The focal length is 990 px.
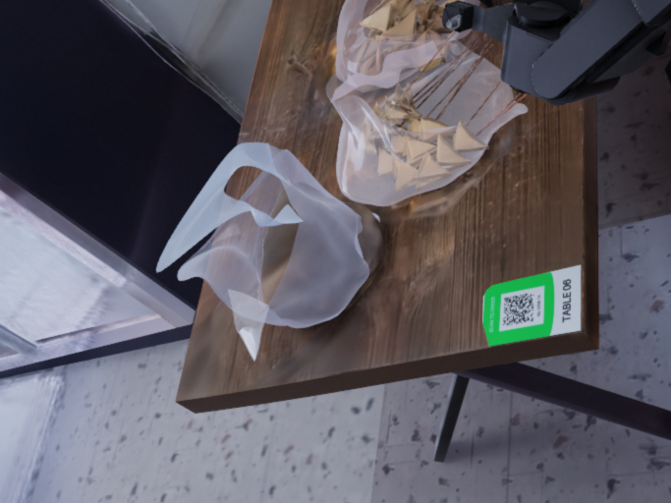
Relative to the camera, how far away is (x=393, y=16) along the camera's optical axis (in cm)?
146.4

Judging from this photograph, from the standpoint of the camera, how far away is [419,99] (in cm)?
140.3

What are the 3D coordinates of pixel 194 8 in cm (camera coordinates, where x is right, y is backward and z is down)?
(-35.1, -244.3, -60.3)

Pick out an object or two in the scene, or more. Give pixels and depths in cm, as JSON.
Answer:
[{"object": "translucent plastic bag", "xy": [378, 179], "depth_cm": 132.9}]

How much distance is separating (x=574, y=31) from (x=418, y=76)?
0.534m

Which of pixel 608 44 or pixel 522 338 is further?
pixel 522 338

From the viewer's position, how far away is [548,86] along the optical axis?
35.31 inches

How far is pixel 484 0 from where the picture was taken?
4.632ft

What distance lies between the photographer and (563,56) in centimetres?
87.3

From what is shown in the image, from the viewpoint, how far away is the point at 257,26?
2.465 metres

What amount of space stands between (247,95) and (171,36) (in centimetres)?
27.2

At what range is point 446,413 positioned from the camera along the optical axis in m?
1.762

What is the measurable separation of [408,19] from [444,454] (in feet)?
2.886

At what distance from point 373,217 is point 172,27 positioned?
138.4 centimetres

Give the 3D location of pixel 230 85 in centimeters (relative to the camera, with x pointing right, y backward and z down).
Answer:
(-28.5, -267.5, -44.9)

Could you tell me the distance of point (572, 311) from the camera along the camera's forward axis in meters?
1.092
